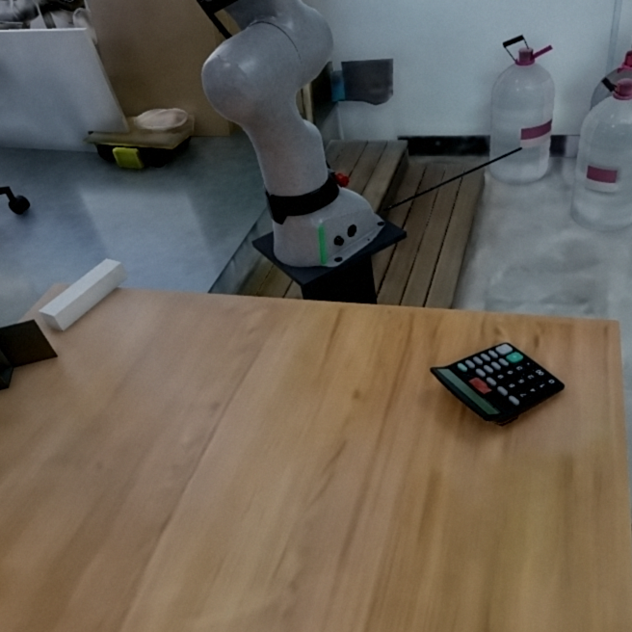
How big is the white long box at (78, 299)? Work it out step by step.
True size ≈ 17.2 cm
Endpoints: (46, 324), (123, 265)
Size in pixels = sqrt((123 - 46)^2 + (324 - 265)^2) = 97 px
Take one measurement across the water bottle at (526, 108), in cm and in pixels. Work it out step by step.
True size ≈ 25.0 cm
Endpoints: (491, 107), (552, 110)
Size in pixels = sqrt((552 - 491)^2 + (110 - 107)^2) = 61 px
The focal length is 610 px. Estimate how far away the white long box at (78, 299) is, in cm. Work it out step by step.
Depth = focal length * true size / size in pixels = 610 * 17.2 / 97 = 108.2 cm
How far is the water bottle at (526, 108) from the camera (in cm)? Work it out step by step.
Depth = focal length * true size / size in pixels = 610 * 25.0 / 61 = 250.0 cm
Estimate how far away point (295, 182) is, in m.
1.005
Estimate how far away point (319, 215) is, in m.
1.055
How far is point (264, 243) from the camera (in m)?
1.176
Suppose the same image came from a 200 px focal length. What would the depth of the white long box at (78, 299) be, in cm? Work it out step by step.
Depth = focal length * true size / size in pixels = 200 * 17.2 / 97 = 35.5 cm
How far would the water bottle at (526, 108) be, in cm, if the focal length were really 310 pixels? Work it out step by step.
Depth = focal length * true size / size in pixels = 310 * 25.0 / 61 = 127.0 cm
